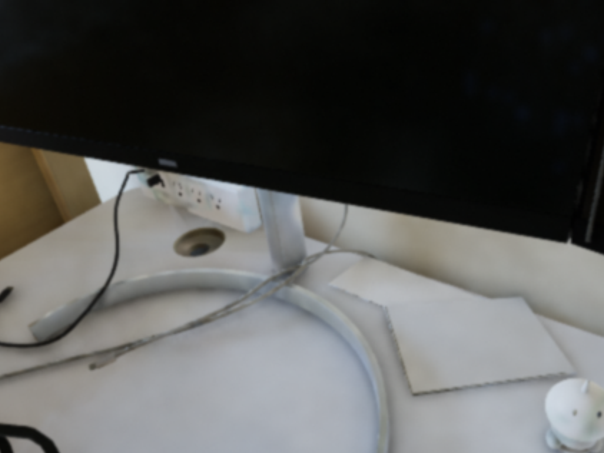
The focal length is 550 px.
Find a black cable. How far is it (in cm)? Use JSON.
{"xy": [7, 291], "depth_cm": 65.8}
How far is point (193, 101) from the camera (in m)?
0.39
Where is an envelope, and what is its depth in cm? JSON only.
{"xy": [394, 287], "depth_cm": 59.8}
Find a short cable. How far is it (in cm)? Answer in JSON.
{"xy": [106, 361], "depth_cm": 54.9}
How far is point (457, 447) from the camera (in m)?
0.44
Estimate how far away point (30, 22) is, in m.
0.42
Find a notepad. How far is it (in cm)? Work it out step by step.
Location: (461, 346)
Edges: (398, 351), (546, 331)
Span in pixels = sqrt((546 - 398)^2 + (351 - 331)^2) = 149 px
True span: about 14.2 cm
Depth = focal length * true span / span in pixels = 550 * 14.2 / 149 = 52.4 cm
